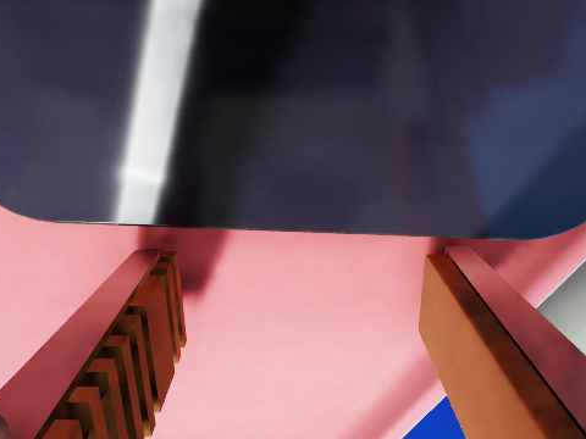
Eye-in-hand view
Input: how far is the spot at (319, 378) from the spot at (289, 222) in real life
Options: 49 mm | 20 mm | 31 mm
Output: 49 mm
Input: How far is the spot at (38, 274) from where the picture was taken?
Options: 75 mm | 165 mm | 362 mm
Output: 75 mm
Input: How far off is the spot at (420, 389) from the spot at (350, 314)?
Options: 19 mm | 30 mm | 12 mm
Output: 30 mm
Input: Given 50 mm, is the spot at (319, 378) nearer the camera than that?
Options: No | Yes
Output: No
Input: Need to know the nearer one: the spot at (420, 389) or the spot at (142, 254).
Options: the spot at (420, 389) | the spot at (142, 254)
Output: the spot at (142, 254)
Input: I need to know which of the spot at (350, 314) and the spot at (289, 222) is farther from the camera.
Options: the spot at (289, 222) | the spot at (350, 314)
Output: the spot at (350, 314)
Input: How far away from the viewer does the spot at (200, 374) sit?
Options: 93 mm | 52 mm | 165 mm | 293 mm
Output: 93 mm
